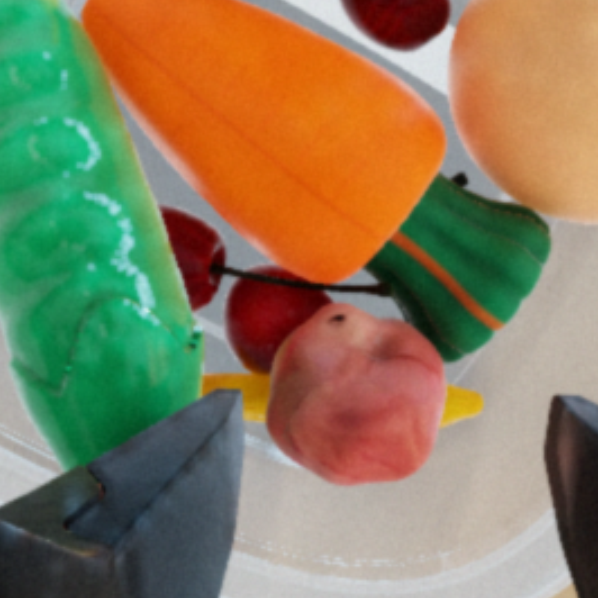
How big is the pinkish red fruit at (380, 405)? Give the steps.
True size ≈ 2.9 cm
Opposite edges: (271, 373), (440, 423)
Size in the image = √((440 − 271)² + (423 − 373)²) = 176 px
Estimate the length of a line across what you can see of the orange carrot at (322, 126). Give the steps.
True size ≈ 3.7 cm
Opposite edges: (241, 235), (373, 60)
Size in the image = √((373 − 241)² + (235 − 60)²) = 219 px
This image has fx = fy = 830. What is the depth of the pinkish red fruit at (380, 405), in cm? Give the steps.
Distance = focal length × true size ÷ size in the image = 830 × 2.9 ÷ 176 = 13.7 cm
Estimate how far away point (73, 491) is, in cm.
7.3
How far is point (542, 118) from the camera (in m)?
0.123
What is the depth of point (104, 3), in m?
0.126
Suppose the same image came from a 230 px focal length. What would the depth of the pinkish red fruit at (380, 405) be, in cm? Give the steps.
Distance = focal length × true size ÷ size in the image = 230 × 2.9 ÷ 176 = 3.8 cm
